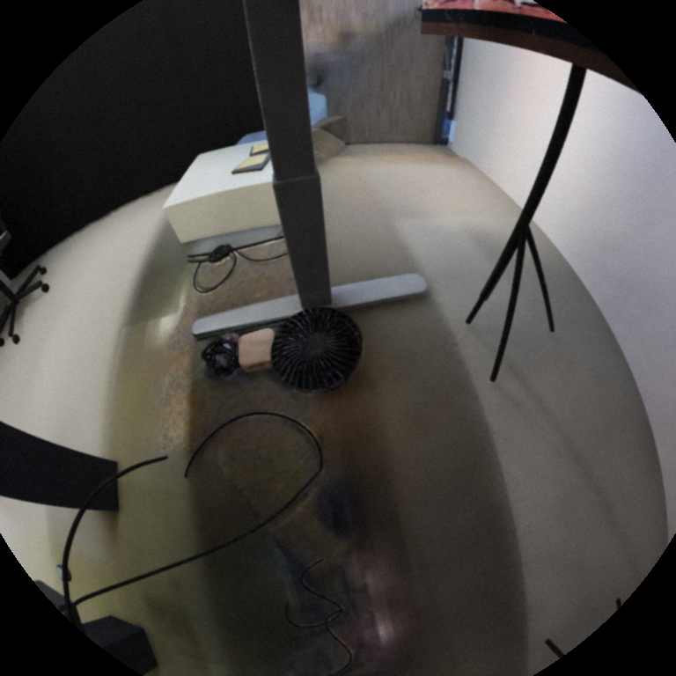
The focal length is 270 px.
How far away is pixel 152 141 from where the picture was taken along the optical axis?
3.192ft

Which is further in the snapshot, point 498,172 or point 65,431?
point 498,172

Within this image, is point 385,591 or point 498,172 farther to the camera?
point 498,172

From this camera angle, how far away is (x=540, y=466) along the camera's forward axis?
46.9 centimetres

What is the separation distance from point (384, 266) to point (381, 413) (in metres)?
0.446

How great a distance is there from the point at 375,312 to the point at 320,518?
1.706 feet

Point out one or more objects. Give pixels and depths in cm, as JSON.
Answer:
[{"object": "black ribbed disc", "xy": [316, 354], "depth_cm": 55.5}]

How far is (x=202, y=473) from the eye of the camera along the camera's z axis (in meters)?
0.508

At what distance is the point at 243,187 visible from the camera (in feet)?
2.519

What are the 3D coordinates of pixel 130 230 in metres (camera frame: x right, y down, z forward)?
(-1.113, -0.579, 1.061)

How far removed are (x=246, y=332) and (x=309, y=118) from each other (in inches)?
21.27

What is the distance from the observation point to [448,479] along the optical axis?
0.487m

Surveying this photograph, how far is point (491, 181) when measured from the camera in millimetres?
1125

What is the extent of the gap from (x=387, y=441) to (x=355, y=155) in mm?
1429

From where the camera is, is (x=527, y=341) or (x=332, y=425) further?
(x=527, y=341)

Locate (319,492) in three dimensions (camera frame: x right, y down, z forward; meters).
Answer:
(-0.039, 0.318, 0.491)

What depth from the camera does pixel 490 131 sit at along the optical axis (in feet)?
3.193

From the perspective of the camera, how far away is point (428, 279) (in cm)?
76.2
